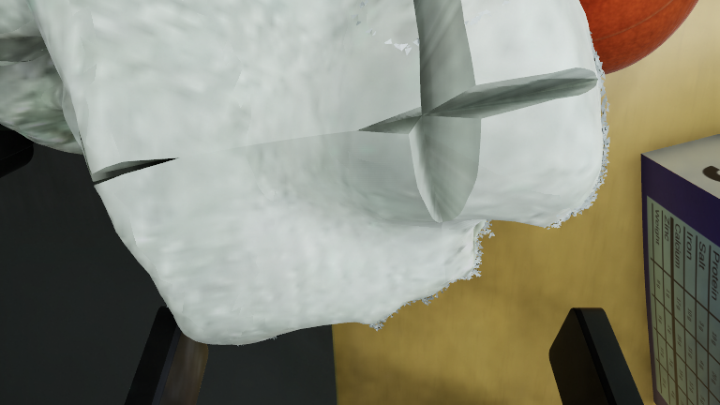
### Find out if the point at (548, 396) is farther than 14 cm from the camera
yep

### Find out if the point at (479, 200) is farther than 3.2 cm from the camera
yep

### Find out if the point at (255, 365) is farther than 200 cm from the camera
nope

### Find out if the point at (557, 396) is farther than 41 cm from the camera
nope

